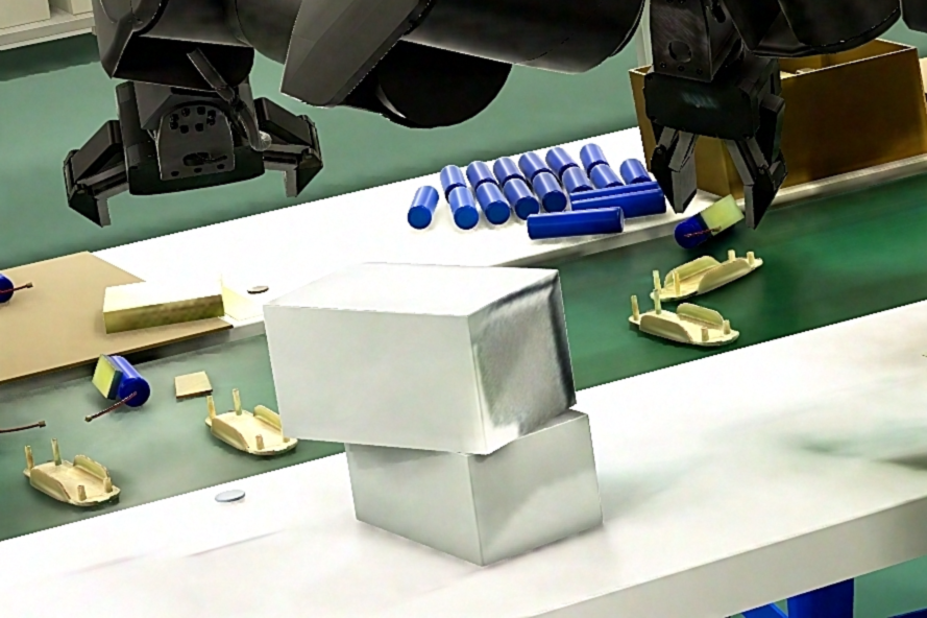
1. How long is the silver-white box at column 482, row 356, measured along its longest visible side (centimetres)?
About 16cm
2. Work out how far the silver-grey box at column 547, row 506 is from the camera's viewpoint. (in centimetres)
About 168cm
